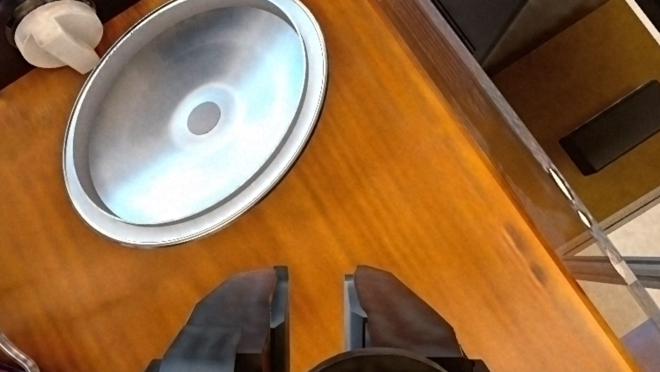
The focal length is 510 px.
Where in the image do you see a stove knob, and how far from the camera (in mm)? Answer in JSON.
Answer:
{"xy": [56, 23], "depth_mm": 161}

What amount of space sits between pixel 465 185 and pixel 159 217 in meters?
0.103

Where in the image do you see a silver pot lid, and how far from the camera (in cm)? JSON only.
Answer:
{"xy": [224, 135], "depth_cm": 16.9}

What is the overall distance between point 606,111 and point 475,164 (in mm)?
582

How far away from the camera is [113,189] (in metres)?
0.168

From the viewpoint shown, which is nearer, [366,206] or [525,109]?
[366,206]

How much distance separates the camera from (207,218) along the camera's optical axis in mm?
143

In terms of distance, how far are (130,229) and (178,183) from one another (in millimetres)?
21

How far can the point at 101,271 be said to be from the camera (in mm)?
181

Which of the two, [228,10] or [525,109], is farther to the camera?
[525,109]

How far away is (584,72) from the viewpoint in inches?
28.09

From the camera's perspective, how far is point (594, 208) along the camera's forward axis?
27.15 inches

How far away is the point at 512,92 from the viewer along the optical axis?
713 millimetres

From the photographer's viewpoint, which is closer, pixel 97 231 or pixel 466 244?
pixel 97 231

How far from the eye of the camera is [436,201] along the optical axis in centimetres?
18.0

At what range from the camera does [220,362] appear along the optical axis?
0.246 feet

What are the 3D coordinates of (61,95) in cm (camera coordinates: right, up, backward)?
(-10.1, 3.4, -19.0)

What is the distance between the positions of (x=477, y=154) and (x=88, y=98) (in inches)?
5.50

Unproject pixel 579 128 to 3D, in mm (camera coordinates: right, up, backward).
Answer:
(320, 73, -668)
